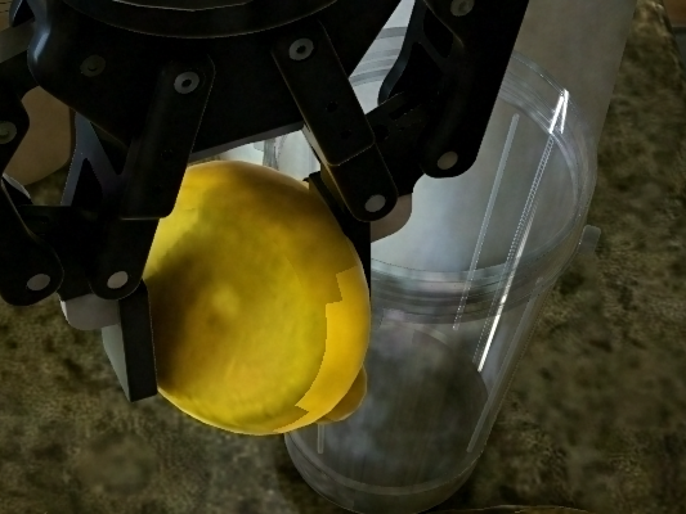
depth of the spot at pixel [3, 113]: 14.9 inches.
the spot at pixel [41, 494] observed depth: 26.1 inches.
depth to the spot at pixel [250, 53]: 15.6 inches.
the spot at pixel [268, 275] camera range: 17.2 inches.
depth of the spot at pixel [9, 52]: 15.1 inches.
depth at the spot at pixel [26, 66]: 15.2 inches.
